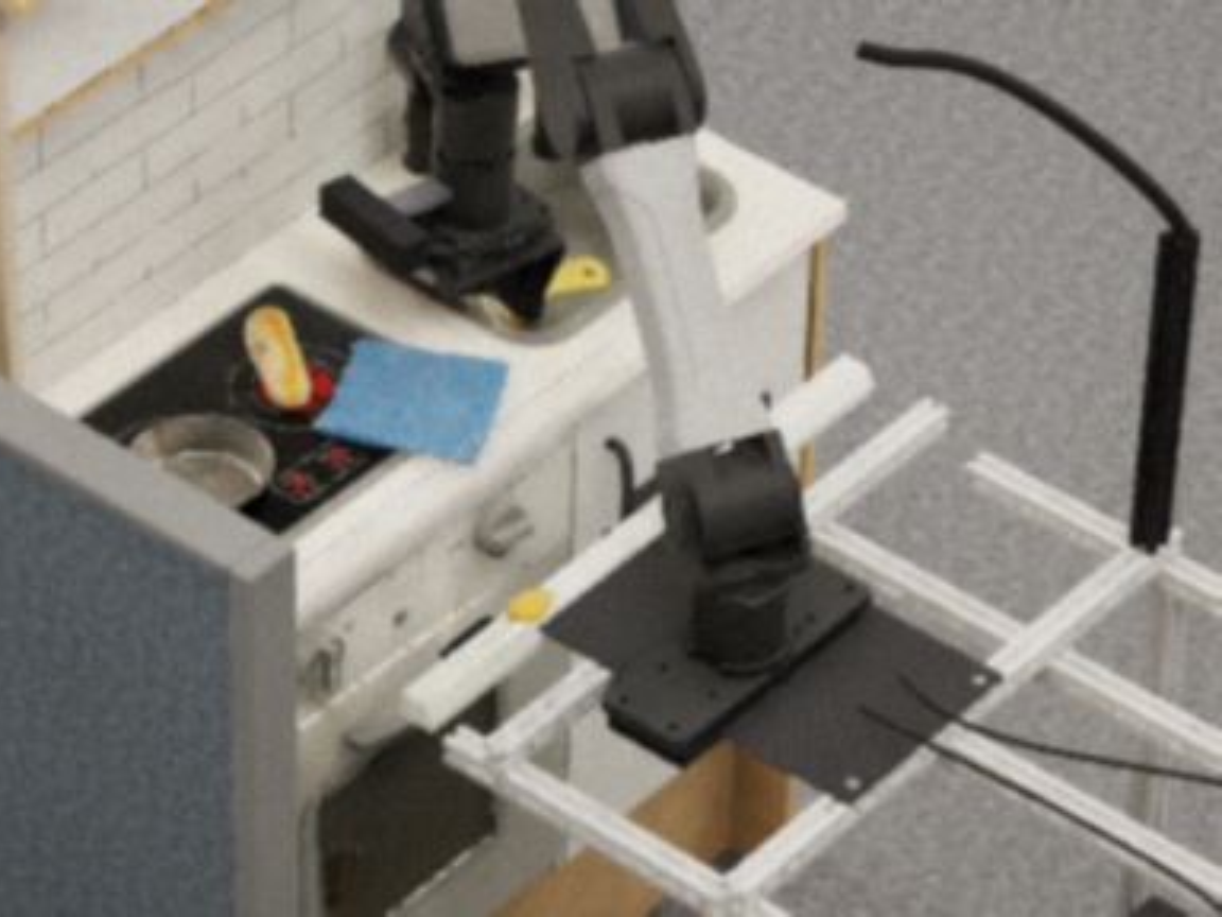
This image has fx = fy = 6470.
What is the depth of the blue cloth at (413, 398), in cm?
446.3
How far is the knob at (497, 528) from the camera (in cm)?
445.5
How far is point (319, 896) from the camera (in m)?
4.41
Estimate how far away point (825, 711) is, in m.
4.12
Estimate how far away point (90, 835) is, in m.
4.13
